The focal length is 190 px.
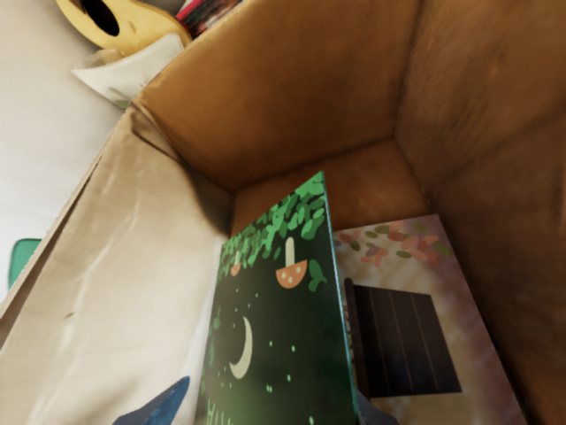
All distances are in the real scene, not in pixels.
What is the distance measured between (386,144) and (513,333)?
218 millimetres

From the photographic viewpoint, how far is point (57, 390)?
5.42 inches

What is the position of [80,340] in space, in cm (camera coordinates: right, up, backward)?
(-16.3, -10.3, -15.4)

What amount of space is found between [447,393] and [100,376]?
0.27 meters

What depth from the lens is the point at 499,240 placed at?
123 millimetres

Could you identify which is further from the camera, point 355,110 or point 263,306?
point 355,110

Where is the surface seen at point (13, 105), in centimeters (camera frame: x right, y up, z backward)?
(-47.3, 18.7, -33.6)

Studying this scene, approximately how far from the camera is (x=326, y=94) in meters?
0.22

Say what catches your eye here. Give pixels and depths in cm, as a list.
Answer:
- dark green books (270, 281): 16.1 cm

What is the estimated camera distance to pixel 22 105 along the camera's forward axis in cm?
34.4

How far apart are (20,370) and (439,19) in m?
0.37

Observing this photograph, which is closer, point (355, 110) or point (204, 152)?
point (355, 110)

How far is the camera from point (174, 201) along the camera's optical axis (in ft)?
0.86

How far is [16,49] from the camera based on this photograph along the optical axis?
343 millimetres

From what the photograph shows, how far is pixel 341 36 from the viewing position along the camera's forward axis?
17.4 cm

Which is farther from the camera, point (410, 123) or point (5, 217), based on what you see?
point (5, 217)

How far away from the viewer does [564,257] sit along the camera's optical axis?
88 mm

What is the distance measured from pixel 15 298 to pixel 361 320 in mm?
264
